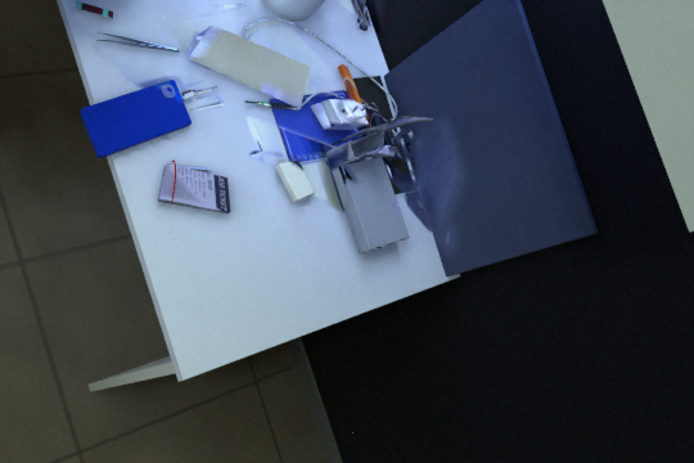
The z-distance from the camera to the job ticket packet located at <206, 189> is 100.5 cm.
The real width of the blue rectangular slab located at <148, 112> is roughly 7.4 cm.
A grasp on the job ticket packet located at <206, 189> requires a jaw opening of about 6.5 cm.
Between the job ticket packet located at <206, 189> and the grey power supply located at <368, 189>, the physically larger object is the grey power supply.
The physical length of the blue rectangular slab located at <148, 112> comes to roughly 14.6 cm.
The small white box located at <294, 187> sits 107.3 cm from the camera.
